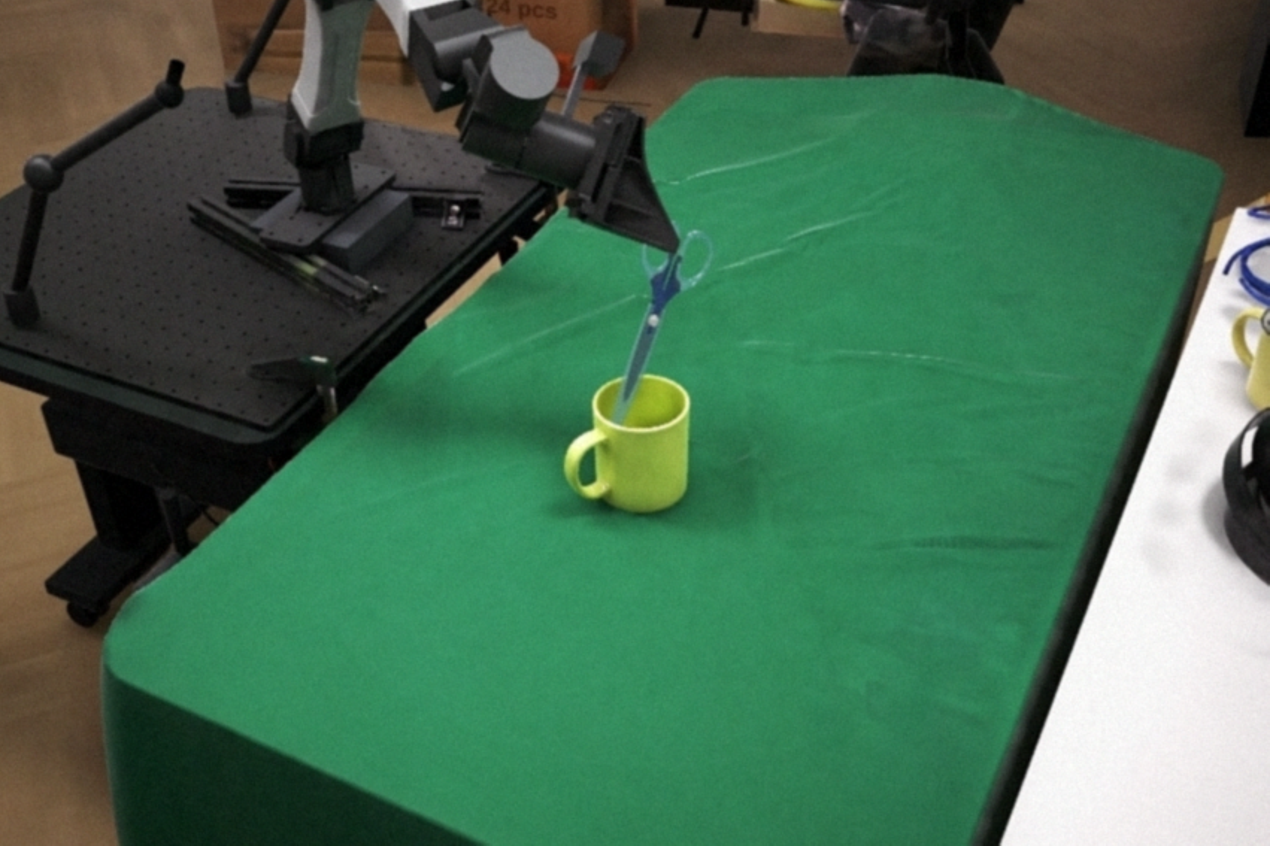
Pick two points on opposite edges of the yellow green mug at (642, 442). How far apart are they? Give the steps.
Real size ≈ 10.2 cm
Edges: (574, 441), (687, 444)
Size in the image = √((687 − 574)² + (444 − 441)²) = 113 px
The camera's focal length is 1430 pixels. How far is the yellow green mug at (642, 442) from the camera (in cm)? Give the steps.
Depth = focal length × real size ÷ size in the image = 1430 × 10.2 ÷ 113 = 129.1 cm
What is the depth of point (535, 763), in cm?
107.2
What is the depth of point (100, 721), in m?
2.12
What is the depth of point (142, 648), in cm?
119.5
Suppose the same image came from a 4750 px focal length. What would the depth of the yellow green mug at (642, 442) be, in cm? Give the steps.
Depth = focal length × real size ÷ size in the image = 4750 × 10.2 ÷ 113 = 428.8 cm
